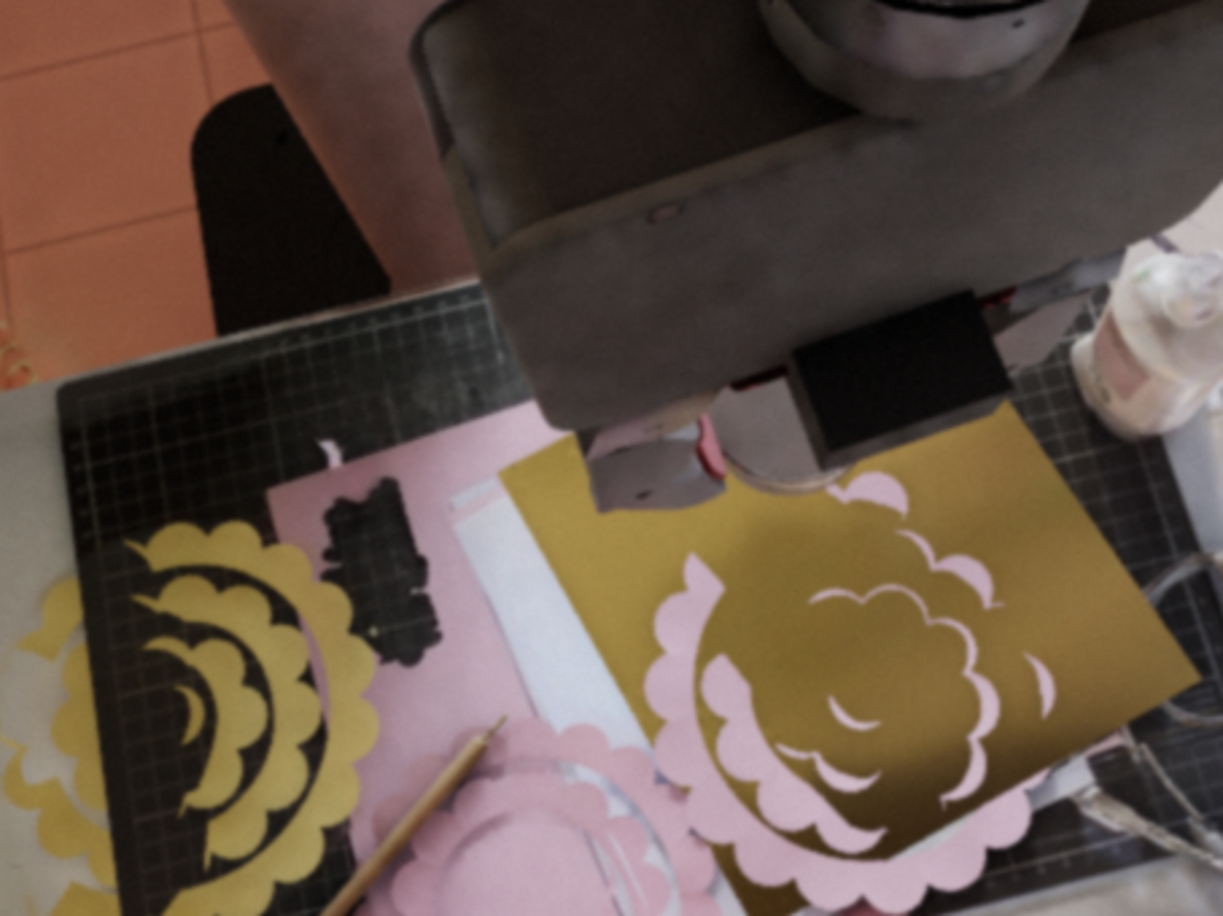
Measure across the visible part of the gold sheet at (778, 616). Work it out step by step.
Actual size ≈ 20.3 cm
Opposite edges: (627, 703), (1050, 460)
Size in pixels = √((1050 − 627)² + (703 − 460)²) = 488 px
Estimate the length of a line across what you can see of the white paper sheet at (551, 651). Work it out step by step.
Actual size ≈ 2.9 cm
Opposite edges: (524, 667), (587, 632)
Size in pixels = √((587 − 524)² + (667 − 632)²) = 72 px
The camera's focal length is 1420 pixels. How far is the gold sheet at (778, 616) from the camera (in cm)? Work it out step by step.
Distance from the camera = focal length × actual size / size in pixels = 1420 × 20.3 / 488 = 59.1 cm
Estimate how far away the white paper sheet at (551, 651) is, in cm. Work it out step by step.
Distance from the camera = focal length × actual size / size in pixels = 1420 × 2.9 / 72 = 57.2 cm
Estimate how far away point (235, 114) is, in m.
1.255
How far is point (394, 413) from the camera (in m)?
0.618
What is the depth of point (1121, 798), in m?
0.564
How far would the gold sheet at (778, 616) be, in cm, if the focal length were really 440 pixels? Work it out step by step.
Distance from the camera = focal length × actual size / size in pixels = 440 × 20.3 / 488 = 18.3 cm
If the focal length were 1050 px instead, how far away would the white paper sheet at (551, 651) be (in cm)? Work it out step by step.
Distance from the camera = focal length × actual size / size in pixels = 1050 × 2.9 / 72 = 42.3 cm
